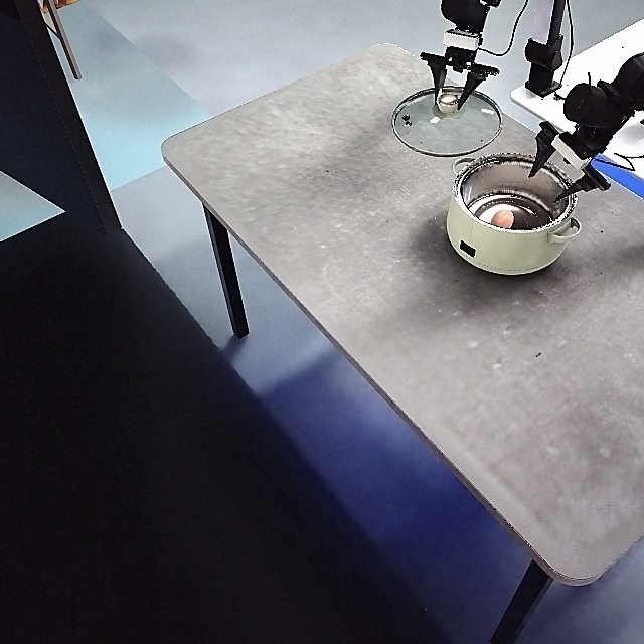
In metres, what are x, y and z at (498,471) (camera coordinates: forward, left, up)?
(1.141, -0.291, -0.246)

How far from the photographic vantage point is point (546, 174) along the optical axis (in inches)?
55.81

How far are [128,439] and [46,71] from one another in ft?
3.77

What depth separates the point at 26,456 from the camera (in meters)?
2.06

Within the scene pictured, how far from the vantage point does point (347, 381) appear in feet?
7.12

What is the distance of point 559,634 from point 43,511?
1.40m

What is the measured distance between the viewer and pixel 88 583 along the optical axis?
5.953 feet

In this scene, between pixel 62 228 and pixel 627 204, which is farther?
pixel 62 228

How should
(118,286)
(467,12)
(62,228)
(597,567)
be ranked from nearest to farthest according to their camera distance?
(597,567)
(467,12)
(118,286)
(62,228)

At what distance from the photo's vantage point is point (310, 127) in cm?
175.8

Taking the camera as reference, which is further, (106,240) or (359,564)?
(106,240)

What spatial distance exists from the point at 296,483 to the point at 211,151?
936mm

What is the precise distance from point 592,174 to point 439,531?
104.9 centimetres

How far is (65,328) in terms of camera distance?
2364 mm

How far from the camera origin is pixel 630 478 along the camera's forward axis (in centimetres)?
112.2

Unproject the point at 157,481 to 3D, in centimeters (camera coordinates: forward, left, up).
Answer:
(198.8, 47.2, -45.8)

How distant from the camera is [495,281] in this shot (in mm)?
1402
